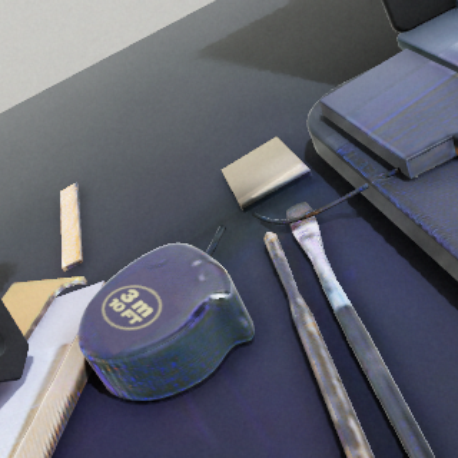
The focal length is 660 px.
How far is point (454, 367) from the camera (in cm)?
19.3
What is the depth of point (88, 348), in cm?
23.6
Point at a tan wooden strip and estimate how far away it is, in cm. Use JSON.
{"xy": [67, 225], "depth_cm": 37.1}
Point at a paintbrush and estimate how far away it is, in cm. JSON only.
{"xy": [314, 242], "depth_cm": 25.8}
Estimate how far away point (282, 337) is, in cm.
23.3
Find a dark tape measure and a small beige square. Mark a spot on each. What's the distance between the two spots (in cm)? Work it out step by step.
Dark tape measure: at (196, 305), depth ≈ 22.8 cm
Small beige square: at (271, 162), depth ≈ 32.6 cm
Offset across the image ≈ 7.5 cm
Depth offset = 32.6 − 22.8 = 9.8 cm
Straight-line distance = √(offset across the image² + depth offset²) = √(7.5² + 9.8²) = 12.3 cm
